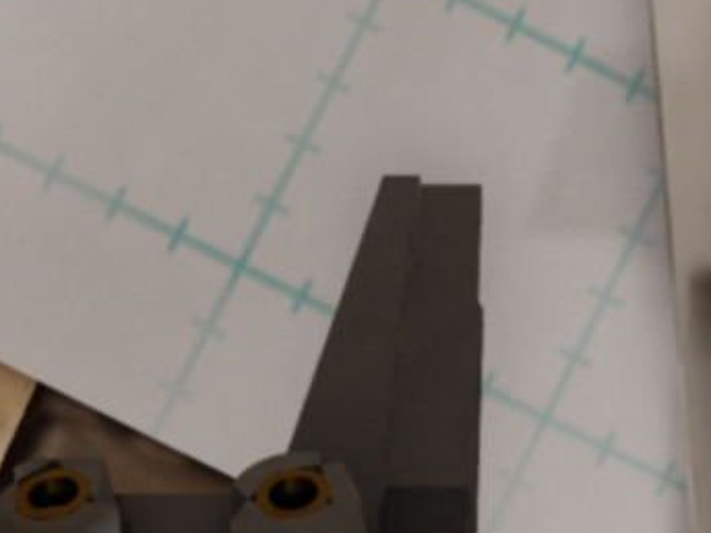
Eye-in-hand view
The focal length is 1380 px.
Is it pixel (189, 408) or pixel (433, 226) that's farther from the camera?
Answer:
Pixel (189, 408)
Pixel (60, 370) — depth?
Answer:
204 mm
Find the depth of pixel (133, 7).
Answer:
203 mm
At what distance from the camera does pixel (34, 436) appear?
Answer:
214 mm
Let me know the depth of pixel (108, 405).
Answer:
204 mm
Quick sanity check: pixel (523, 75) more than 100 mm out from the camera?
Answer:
Yes
